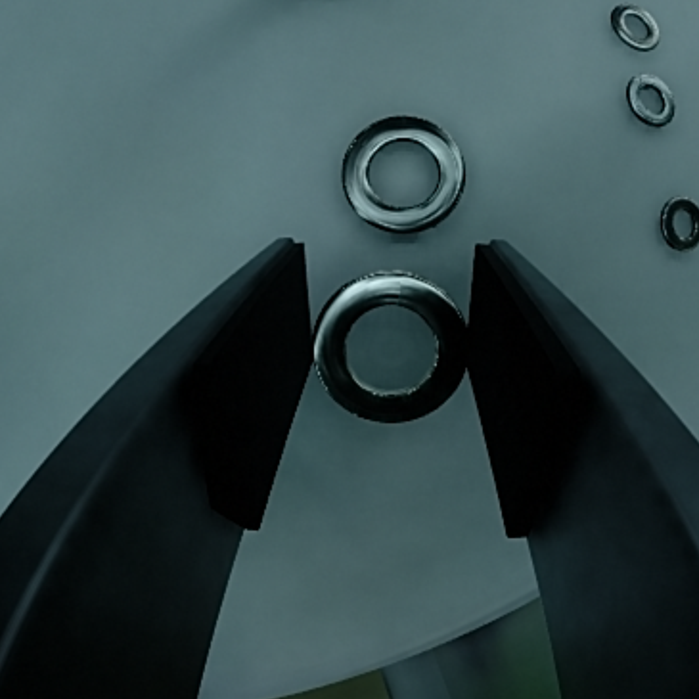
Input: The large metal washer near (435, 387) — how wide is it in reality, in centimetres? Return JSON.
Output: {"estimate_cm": 3.5}
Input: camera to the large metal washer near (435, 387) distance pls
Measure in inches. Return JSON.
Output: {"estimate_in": 3.8}
